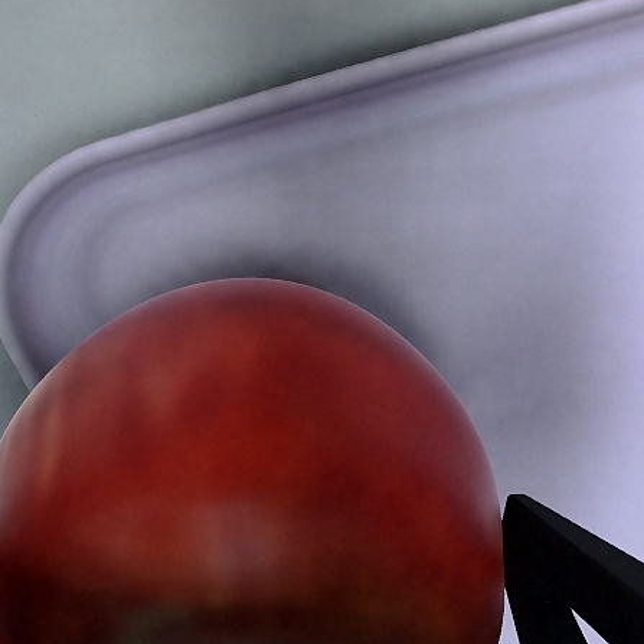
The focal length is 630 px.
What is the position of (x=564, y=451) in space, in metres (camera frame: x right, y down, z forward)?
(0.058, 0.031, 0.155)

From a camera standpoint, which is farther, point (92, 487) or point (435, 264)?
point (435, 264)

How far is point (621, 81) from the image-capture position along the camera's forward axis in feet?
0.386

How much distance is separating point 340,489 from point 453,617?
2.4 centimetres

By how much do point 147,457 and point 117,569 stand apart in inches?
0.49

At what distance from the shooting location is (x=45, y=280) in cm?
11.6

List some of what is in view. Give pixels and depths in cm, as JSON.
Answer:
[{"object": "red apple", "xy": [182, 618], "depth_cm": 6.7}]

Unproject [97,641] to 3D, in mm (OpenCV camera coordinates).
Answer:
(-26, 37, 69)

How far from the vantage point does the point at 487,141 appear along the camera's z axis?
12.0 centimetres

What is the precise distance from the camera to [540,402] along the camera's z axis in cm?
14.8

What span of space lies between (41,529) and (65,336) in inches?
2.36

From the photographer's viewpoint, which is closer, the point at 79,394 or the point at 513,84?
the point at 79,394

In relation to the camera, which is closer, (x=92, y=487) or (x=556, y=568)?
(x=92, y=487)

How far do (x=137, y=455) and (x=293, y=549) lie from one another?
2.0cm

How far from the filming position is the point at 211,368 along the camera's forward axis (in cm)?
7.5

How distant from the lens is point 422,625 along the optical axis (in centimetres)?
7.5

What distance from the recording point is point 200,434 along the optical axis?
0.069m

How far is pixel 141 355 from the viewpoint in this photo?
3.12 inches
